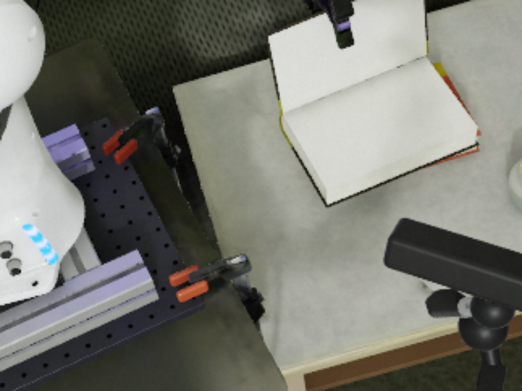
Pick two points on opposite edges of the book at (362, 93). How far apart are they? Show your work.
Actual size ≈ 24.5 cm
Endpoints: (279, 127), (432, 65)
Apparent size = √((432 − 279)² + (127 − 65)²) = 165 px
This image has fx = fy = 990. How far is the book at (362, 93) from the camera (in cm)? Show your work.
Depth = focal length × actual size / apparent size = 990 × 24.5 / 165 = 147.0 cm
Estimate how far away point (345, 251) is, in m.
1.436
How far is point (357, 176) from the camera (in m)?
1.402
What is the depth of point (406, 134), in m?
1.424
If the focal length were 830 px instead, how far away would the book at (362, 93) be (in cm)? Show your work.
Depth = focal length × actual size / apparent size = 830 × 24.5 / 165 = 123.2 cm
